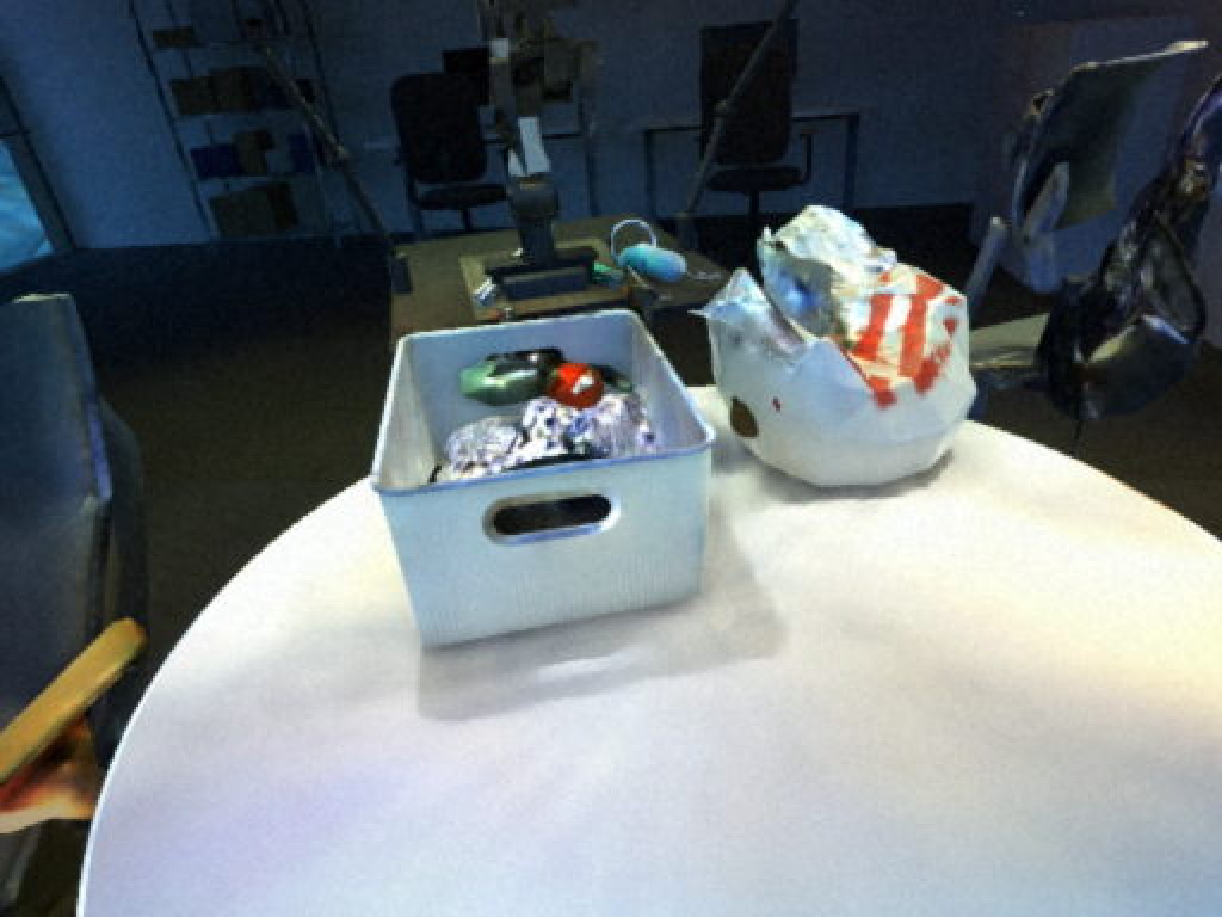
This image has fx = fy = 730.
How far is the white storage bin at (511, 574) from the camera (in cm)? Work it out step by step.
Physical size: about 29.0 cm
Opposite edges: (379, 498), (715, 435)
Apparent size = sqrt((715 - 379)^2 + (498 - 435)^2) = 342 px
Distance = focal length * physical size / apparent size = 730 * 29.0 / 342 = 61.9 cm
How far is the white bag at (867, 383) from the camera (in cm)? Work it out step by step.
Physical size: about 30.9 cm
Opposite edges: (744, 270), (944, 453)
Apparent size = sqrt((944 - 744)^2 + (453 - 270)^2) = 271 px
Distance = focal length * physical size / apparent size = 730 * 30.9 / 271 = 83.2 cm
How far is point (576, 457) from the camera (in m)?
0.787
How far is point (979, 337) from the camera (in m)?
1.477
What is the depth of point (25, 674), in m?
1.037
